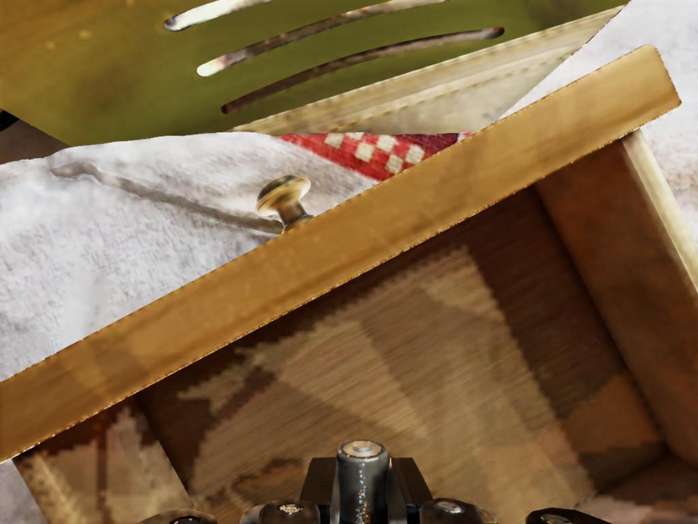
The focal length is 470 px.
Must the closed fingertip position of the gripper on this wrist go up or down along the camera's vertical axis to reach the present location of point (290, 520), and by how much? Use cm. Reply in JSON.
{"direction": "up", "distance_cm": 1.9}

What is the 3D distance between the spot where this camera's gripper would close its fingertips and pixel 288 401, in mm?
61

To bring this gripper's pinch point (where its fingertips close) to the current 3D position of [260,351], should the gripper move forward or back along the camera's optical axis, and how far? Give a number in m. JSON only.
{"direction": "forward", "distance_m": 0.053}

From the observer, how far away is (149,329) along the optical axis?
119mm

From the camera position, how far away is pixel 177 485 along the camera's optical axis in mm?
181

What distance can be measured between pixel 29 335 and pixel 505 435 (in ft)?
0.656

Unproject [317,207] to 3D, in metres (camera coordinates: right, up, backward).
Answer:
(-0.013, 0.023, -0.197)

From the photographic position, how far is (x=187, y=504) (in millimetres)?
181

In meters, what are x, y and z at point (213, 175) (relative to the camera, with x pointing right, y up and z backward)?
(-0.055, 0.035, -0.192)

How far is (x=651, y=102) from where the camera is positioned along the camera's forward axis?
121 millimetres

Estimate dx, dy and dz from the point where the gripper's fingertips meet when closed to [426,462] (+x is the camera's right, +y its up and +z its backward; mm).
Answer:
(27, -14, -55)

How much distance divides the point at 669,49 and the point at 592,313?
4.72 inches

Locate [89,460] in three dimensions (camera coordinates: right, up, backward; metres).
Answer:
(-0.079, -0.060, -0.143)

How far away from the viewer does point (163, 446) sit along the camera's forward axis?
184 mm

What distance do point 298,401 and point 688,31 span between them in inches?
8.92

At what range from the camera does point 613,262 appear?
0.160 meters

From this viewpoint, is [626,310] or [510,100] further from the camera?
[510,100]

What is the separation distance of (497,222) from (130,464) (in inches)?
6.25

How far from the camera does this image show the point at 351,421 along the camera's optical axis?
0.186 meters

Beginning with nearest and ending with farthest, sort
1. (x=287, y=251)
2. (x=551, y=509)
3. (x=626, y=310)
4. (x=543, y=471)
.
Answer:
(x=551, y=509), (x=287, y=251), (x=626, y=310), (x=543, y=471)

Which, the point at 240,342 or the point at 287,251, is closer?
the point at 287,251

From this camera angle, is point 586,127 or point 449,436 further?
point 449,436

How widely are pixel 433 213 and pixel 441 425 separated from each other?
0.102m

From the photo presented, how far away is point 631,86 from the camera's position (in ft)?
0.396

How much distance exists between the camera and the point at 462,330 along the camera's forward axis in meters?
0.186

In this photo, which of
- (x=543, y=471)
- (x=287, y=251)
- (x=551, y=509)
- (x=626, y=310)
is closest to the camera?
(x=551, y=509)

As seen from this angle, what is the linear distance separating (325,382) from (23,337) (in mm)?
129
